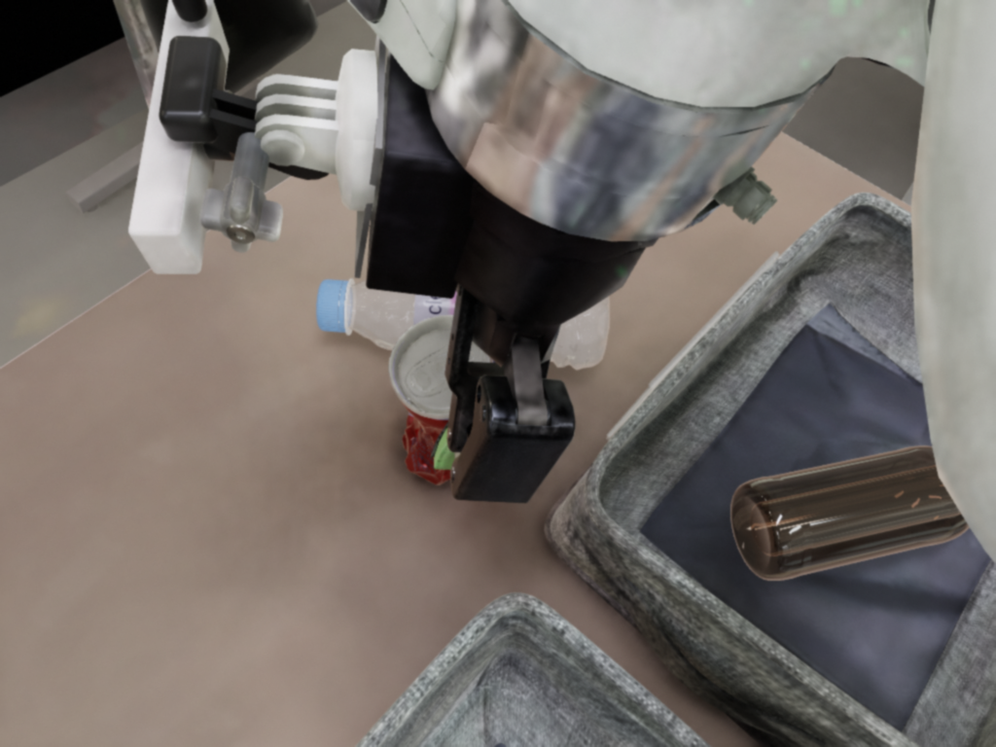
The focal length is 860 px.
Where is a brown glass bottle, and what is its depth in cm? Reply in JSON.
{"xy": [885, 488], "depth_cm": 43.1}
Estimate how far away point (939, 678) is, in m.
0.429
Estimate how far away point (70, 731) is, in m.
0.393
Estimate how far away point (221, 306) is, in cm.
53.3
